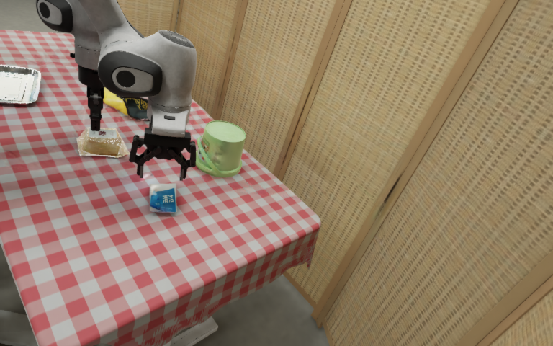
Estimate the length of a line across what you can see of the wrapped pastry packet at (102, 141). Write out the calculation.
Real size ≈ 12.9 cm
Edge pixels: (77, 141), (124, 142)
Size in pixels = √((124 − 77)² + (142 − 141)²) = 47 px
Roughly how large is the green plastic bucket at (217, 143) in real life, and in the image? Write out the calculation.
Real size ≈ 13.5 cm
Edge pixels: (197, 142), (242, 152)
Size in pixels = √((242 − 197)² + (152 − 142)²) = 46 px
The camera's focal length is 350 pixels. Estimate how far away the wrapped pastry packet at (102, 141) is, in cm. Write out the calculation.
Depth = focal length × real size / size in pixels = 350 × 12.9 / 47 = 96.1 cm
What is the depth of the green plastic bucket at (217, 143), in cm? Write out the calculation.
Depth = focal length × real size / size in pixels = 350 × 13.5 / 46 = 102.7 cm
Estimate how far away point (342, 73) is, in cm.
123.3
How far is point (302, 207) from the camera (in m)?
1.042
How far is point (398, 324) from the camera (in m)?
1.093
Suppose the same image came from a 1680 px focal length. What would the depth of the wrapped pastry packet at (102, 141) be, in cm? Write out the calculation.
Depth = focal length × real size / size in pixels = 1680 × 12.9 / 47 = 461.1 cm
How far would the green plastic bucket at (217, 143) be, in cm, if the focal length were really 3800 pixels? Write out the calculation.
Depth = focal length × real size / size in pixels = 3800 × 13.5 / 46 = 1115.2 cm
